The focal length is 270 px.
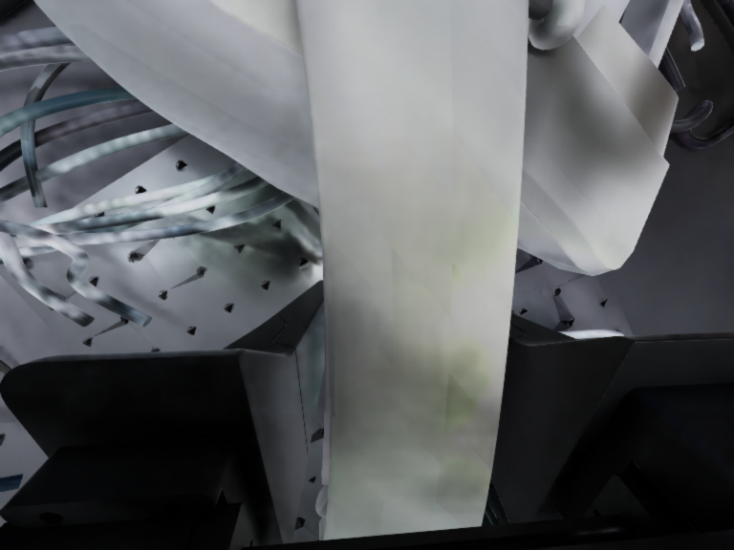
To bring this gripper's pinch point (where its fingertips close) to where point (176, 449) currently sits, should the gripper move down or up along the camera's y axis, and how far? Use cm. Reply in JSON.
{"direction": "down", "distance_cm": 1.7}

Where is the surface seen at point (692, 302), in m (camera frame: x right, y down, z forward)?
(0.241, 0.020, 0.203)

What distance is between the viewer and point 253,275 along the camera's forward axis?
158 mm

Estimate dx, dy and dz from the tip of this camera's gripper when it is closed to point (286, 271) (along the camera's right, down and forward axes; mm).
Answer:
(-49, -9, 49)

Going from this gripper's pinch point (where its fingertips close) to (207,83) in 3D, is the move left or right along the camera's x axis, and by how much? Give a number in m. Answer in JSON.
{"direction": "left", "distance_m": 0.039}

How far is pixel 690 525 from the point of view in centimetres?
3.6

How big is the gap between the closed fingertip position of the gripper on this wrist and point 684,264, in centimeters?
24.2

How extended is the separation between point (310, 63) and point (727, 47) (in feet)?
0.957

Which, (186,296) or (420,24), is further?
(186,296)

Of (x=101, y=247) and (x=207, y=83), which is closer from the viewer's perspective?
(x=207, y=83)

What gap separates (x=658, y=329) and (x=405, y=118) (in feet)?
0.894

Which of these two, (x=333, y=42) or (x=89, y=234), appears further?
(x=89, y=234)

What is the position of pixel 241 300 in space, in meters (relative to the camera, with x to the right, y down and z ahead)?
(-0.073, 0.015, 0.160)

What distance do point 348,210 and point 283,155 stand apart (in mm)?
45

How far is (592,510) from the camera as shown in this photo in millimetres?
46

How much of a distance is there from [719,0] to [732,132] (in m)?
0.077

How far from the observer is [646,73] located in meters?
0.067

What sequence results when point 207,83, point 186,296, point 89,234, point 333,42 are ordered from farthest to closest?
point 186,296, point 89,234, point 207,83, point 333,42

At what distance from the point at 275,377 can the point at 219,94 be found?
65mm

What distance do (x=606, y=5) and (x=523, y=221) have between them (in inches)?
2.18

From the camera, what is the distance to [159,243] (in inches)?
6.00

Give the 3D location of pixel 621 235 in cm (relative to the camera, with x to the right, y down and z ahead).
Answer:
(6.1, -1.0, 6.6)

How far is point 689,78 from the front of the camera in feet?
0.570

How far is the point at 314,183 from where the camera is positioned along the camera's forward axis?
0.303ft

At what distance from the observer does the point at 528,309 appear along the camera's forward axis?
0.179m

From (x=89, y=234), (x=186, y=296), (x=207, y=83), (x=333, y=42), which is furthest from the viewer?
(x=186, y=296)

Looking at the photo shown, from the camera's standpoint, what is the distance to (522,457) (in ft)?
0.198
